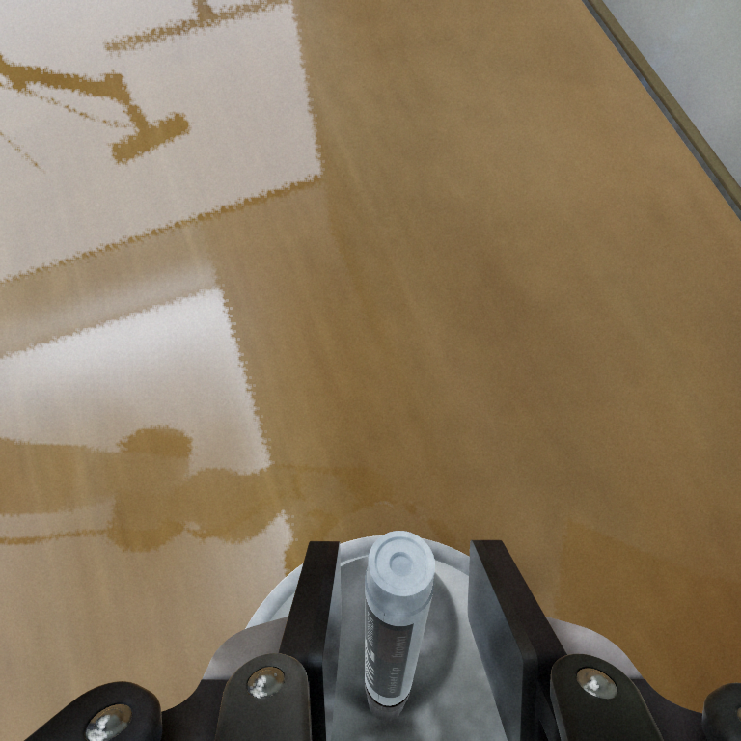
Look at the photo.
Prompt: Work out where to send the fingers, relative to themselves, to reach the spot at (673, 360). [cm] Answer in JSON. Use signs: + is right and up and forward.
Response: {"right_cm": 15.9, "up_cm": 4.2, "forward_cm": 13.1}

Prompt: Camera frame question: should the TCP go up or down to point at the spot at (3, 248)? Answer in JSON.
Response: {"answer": "up"}

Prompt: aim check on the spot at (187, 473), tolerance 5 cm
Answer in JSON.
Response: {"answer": false}

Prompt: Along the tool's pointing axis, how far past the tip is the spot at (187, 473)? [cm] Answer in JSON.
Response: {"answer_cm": 11.0}

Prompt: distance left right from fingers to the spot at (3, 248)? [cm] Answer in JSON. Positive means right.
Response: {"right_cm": -23.0}

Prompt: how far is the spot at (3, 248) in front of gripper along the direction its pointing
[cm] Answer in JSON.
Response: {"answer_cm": 16.2}

